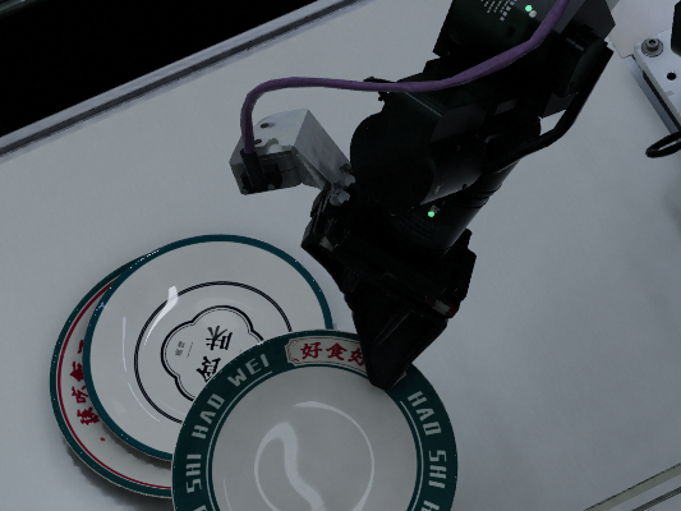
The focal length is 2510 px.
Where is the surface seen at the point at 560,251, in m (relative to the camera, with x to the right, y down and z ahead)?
(0.161, -0.003, 1.837)

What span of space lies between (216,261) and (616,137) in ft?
1.036

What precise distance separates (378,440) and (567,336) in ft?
0.847

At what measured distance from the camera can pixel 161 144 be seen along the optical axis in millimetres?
1924

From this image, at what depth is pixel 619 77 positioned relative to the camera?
6.274 ft

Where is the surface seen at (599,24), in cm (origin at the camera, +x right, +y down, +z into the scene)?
(14.9, -13.2, 144.1)

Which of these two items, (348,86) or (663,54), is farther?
(663,54)

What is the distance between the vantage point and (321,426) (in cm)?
158.2

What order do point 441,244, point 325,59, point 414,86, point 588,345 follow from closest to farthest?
point 414,86 < point 441,244 < point 588,345 < point 325,59

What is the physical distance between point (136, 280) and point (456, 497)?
0.950ft

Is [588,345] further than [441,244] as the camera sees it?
Yes

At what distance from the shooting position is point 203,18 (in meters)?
2.490

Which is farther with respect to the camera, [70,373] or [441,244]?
[70,373]

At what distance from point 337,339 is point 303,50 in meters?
0.448

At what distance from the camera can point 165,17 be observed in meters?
2.496

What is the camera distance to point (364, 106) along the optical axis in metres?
1.923

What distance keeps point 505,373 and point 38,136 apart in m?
0.455

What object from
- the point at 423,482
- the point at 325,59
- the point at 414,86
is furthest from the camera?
the point at 325,59

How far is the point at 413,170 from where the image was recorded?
1.393 meters

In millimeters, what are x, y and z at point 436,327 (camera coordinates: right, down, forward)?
(58, 44, 1524)

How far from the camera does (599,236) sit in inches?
72.42

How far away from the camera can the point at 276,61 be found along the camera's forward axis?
1.954 metres

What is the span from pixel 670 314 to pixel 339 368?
12.88 inches
